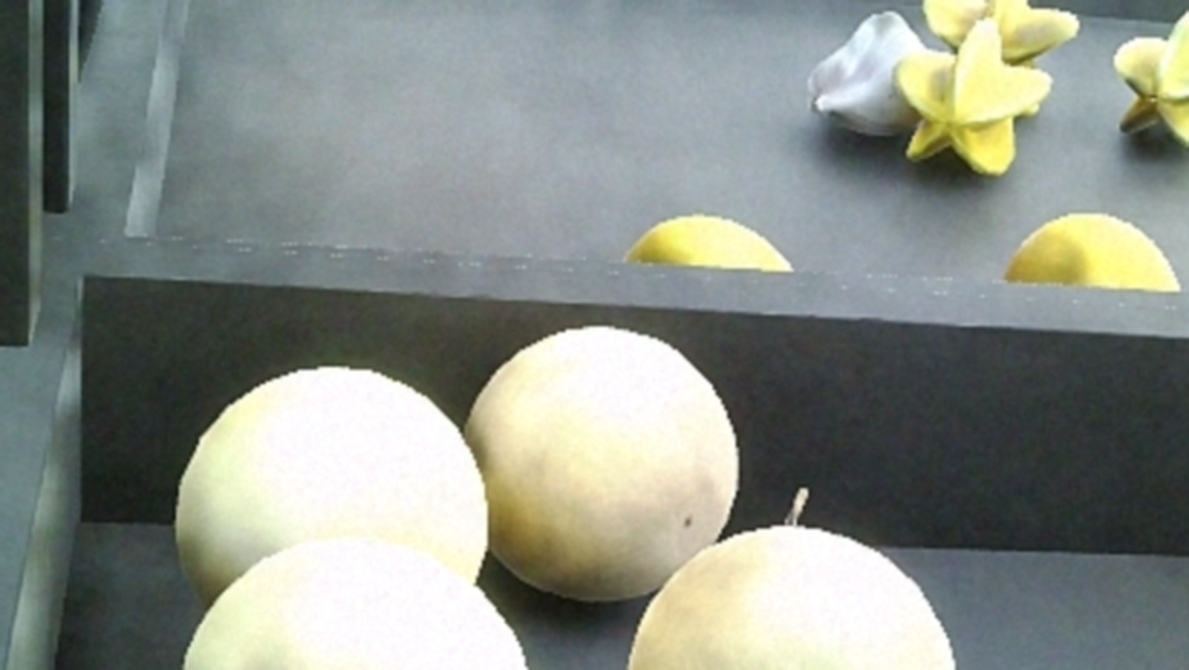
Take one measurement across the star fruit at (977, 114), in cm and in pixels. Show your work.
Physical span ≈ 6.7 cm
Edges: (915, 52), (1012, 149)
Apparent span = √((1012 − 915)² + (149 − 52)²) = 137 px
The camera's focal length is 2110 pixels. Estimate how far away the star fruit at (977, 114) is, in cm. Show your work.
Depth = focal length × physical span ÷ apparent span = 2110 × 6.7 ÷ 137 = 103.2 cm
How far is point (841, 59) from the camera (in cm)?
103.3
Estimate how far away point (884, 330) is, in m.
0.61
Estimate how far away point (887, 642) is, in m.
0.45
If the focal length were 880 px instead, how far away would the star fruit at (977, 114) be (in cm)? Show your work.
Depth = focal length × physical span ÷ apparent span = 880 × 6.7 ÷ 137 = 43.0 cm
